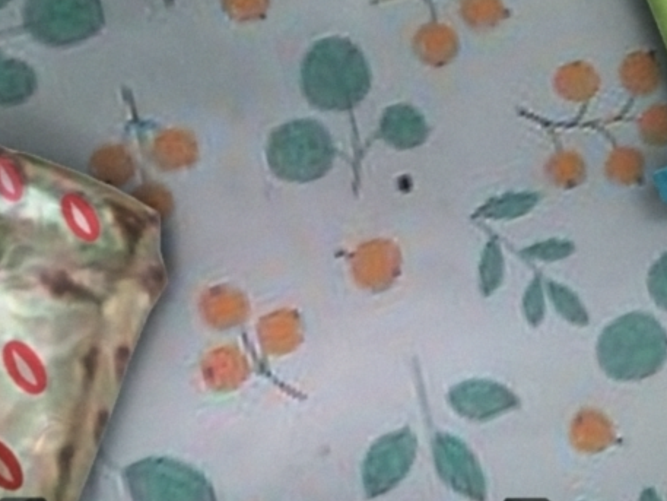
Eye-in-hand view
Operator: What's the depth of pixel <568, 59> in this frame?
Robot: 30.1cm.
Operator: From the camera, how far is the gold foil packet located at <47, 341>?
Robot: 23.1cm.
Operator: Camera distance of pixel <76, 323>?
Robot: 23.3cm.
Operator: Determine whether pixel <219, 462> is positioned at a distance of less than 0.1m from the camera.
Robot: No.
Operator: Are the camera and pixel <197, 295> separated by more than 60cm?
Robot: No.
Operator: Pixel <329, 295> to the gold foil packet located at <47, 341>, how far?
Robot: 12.3cm.
